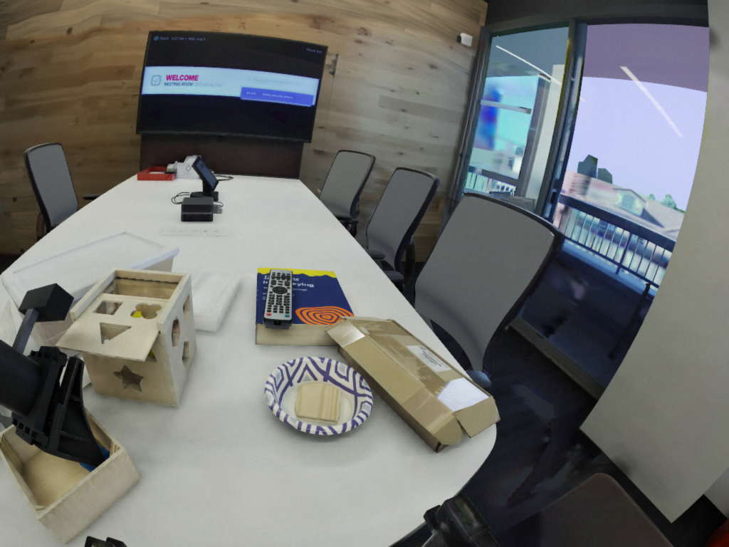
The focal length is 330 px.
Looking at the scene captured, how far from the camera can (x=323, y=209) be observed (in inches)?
62.65

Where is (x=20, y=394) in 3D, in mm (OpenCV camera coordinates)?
(-299, 105, 164)

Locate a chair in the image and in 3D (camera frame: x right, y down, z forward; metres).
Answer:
(476, 267), at (0.358, -0.019, 1.025)

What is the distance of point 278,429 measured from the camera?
40.3 cm

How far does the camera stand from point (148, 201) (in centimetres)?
127.6

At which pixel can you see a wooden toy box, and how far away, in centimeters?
(106,362), 33.8 centimeters

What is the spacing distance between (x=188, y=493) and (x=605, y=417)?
5.972ft

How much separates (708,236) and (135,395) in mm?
1843

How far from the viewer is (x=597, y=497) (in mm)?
199

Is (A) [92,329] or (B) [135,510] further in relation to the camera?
(A) [92,329]

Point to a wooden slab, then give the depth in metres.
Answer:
[326, 397], 0.462 metres

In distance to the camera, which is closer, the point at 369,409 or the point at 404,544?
the point at 369,409

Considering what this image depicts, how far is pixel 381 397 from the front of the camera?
0.495 m

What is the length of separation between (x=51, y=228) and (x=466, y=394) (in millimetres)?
1676

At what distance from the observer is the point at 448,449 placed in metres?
0.415

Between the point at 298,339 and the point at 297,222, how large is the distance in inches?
31.75

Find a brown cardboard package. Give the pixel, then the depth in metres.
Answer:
(396,374), 0.448 metres

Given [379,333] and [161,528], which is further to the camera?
[379,333]

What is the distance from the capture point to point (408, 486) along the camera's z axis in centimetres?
35.0

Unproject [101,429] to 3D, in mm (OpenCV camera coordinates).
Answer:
(-285, 169, 255)

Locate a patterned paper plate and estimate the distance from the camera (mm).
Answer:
(357, 409), 443 mm

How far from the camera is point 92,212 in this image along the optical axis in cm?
103.0
